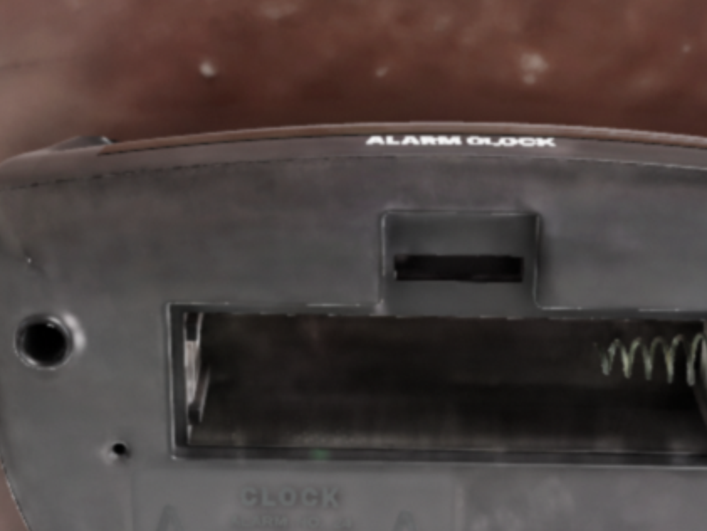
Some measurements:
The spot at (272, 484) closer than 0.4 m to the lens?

Yes.

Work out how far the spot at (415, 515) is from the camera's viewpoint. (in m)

0.181

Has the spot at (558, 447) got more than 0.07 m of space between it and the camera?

Yes.

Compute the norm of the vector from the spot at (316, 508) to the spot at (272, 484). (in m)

0.005

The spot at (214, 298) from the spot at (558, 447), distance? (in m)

0.040

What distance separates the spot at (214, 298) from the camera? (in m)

0.172

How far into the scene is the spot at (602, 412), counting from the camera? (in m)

0.189

